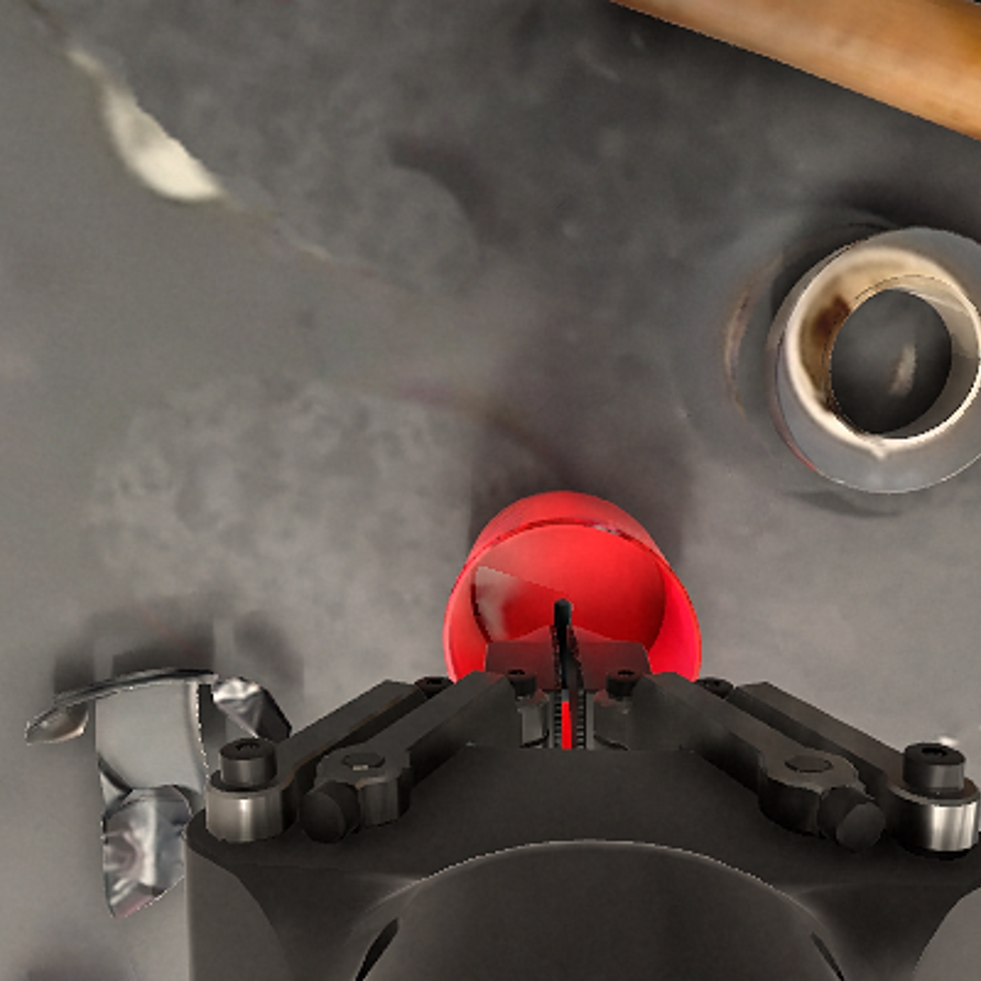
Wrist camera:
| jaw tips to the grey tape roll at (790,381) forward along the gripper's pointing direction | 2.3 centimetres |
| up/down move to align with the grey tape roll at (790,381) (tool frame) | 5.5 centimetres up |
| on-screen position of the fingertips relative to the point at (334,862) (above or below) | above |
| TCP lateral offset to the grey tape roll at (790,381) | 5.3 centimetres right |
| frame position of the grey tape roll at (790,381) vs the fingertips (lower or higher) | higher |
